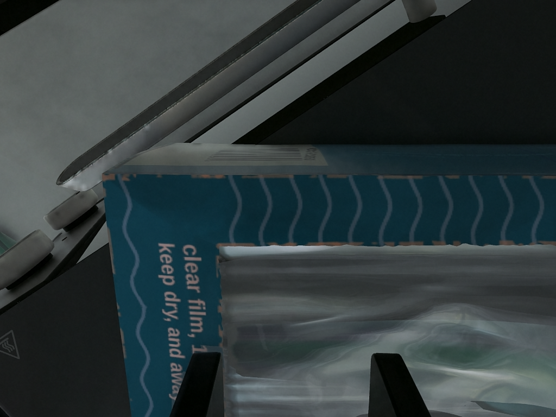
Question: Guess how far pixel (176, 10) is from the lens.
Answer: 36.5 cm

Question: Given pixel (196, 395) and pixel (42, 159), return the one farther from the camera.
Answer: pixel (42, 159)

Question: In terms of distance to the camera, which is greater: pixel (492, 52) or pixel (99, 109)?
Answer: pixel (99, 109)

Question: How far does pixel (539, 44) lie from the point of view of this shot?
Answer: 17.7 cm

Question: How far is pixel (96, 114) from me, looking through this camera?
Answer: 38.6 cm

